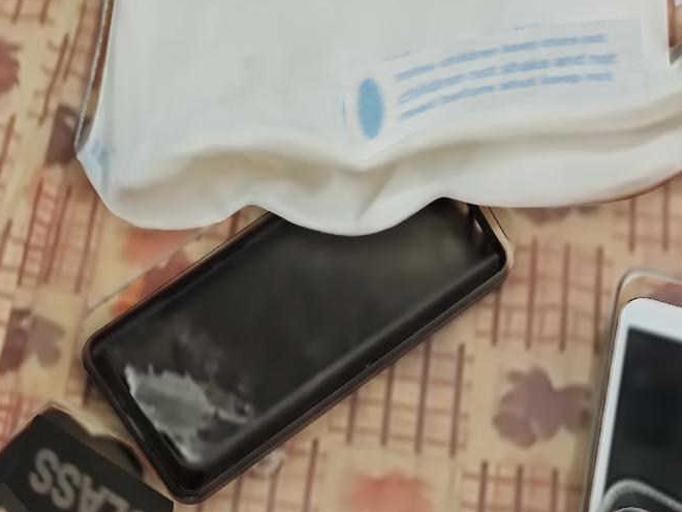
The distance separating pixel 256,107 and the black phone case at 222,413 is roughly 13.8 cm.
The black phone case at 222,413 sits 60.5 cm from the camera.
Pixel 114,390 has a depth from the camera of 60.4 cm.
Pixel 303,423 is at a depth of 59.7 cm.
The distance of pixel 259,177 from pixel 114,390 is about 11.3 cm.
